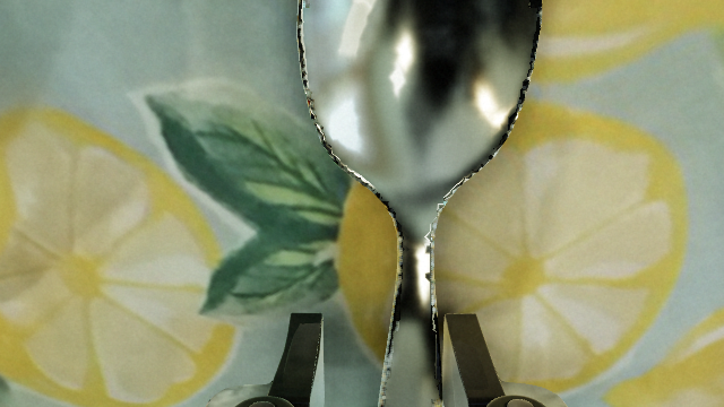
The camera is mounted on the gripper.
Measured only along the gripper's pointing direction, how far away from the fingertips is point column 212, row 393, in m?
Around 0.012 meters.
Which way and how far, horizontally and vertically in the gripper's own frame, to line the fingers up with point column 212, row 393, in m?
0.042 meters left and 0.018 meters down.
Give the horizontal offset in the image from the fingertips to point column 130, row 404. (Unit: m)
0.063 meters left.
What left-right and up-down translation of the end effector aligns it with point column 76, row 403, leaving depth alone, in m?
0.077 meters left and 0.022 meters down.
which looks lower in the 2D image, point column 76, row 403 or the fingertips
Point column 76, row 403.
